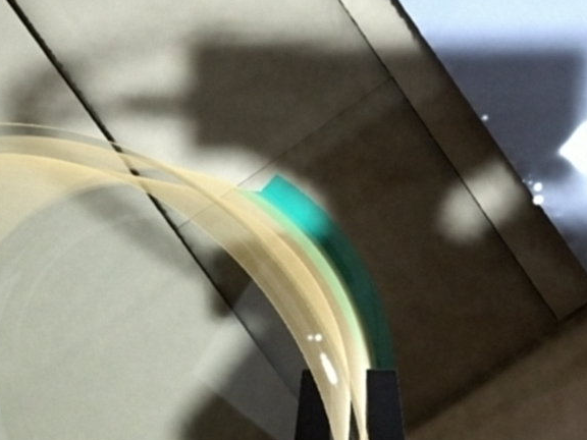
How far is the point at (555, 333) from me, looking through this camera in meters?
0.218 metres.

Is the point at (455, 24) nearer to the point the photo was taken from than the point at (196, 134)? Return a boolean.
True

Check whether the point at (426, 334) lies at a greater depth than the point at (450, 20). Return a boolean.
True

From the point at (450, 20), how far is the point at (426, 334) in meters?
0.133 metres.

